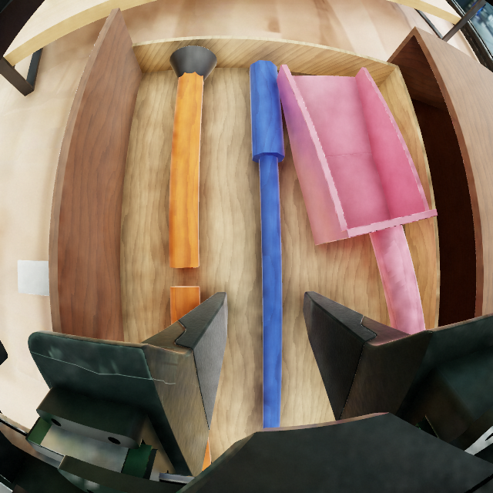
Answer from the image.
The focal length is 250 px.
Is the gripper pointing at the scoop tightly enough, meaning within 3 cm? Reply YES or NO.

NO

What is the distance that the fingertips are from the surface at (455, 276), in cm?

13.0 cm

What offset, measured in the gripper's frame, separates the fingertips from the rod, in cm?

right 0.0 cm, up 6.1 cm, forward 1.4 cm

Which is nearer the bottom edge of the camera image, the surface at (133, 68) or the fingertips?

the fingertips

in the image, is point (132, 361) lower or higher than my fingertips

lower

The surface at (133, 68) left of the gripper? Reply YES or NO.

YES

